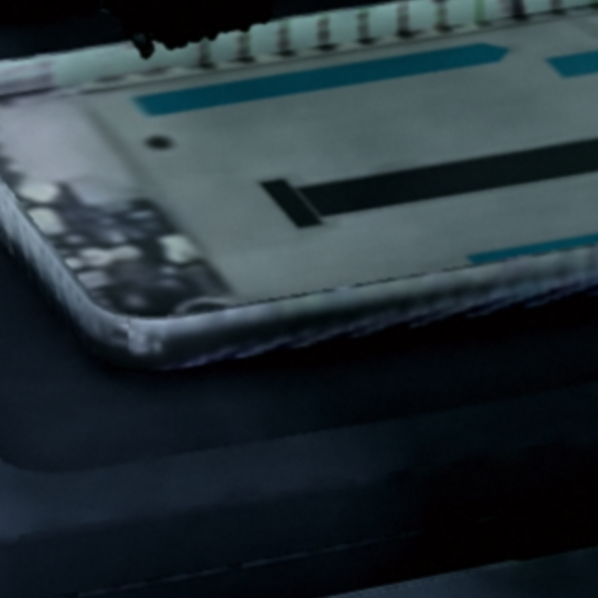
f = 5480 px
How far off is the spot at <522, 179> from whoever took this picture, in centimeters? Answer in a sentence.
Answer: The depth is 73.4 cm.
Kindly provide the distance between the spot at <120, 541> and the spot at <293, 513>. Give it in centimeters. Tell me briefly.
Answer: roughly 2.2 cm
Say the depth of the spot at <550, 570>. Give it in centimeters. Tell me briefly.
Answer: Close to 63.5 cm.
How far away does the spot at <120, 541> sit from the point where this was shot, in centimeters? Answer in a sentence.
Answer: Its depth is about 64.5 cm.
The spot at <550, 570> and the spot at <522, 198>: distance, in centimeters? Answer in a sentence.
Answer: That's roughly 10.5 cm.
